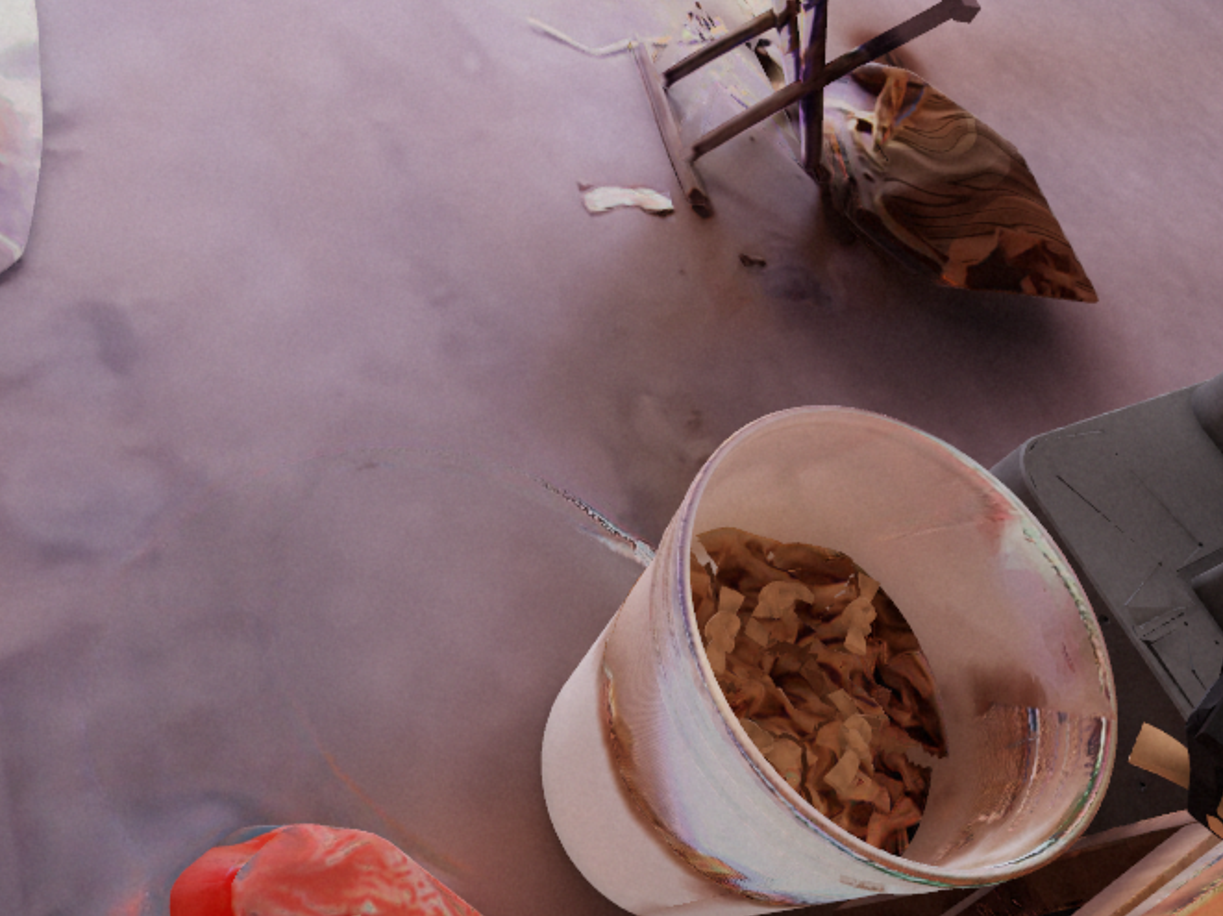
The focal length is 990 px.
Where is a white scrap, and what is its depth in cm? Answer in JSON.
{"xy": [604, 202], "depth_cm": 122.6}
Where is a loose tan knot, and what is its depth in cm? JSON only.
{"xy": [1157, 759], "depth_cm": 36.5}
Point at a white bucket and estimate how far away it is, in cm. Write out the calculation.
Location: (998, 613)
Edges: (558, 692), (1096, 618)
Span in pixels = √((1096 - 558)² + (692 - 618)²) = 543 px
Real span ≈ 39.1 cm
Depth = focal length · real span / span in pixels = 990 · 39.1 / 543 = 71.3 cm
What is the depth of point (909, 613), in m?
0.77
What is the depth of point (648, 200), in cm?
126.0
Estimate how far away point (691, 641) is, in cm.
52.2
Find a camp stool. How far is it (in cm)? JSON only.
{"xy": [790, 78], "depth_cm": 142.5}
